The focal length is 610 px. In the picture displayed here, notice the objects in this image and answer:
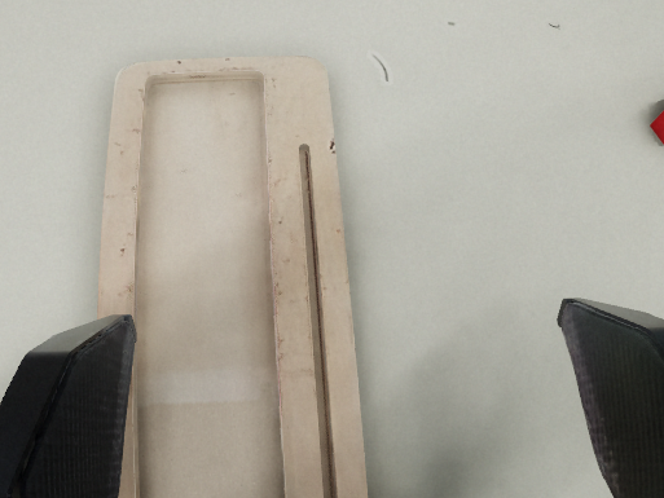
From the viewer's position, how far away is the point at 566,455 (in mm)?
149

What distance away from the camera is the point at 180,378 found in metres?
0.14

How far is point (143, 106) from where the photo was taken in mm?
166

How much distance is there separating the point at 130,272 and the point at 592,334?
10.7 centimetres

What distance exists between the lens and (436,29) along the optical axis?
20.1 centimetres

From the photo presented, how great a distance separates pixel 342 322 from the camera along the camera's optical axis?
0.486ft

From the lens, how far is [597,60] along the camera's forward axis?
207mm

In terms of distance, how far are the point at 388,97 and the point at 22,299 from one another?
12.2 cm

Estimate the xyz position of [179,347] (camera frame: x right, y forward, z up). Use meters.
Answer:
(-0.038, 0.146, -0.024)

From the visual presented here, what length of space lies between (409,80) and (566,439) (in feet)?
0.39

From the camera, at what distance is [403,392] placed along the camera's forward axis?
0.15 meters

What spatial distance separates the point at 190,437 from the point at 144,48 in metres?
0.12

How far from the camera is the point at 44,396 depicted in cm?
6.8

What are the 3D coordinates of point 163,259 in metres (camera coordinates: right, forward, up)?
(-0.043, 0.154, -0.002)

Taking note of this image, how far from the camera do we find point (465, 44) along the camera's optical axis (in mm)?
199

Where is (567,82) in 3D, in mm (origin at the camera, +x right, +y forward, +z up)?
(82, 200, 59)

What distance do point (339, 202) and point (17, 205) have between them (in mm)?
91

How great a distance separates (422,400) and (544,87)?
0.380 feet
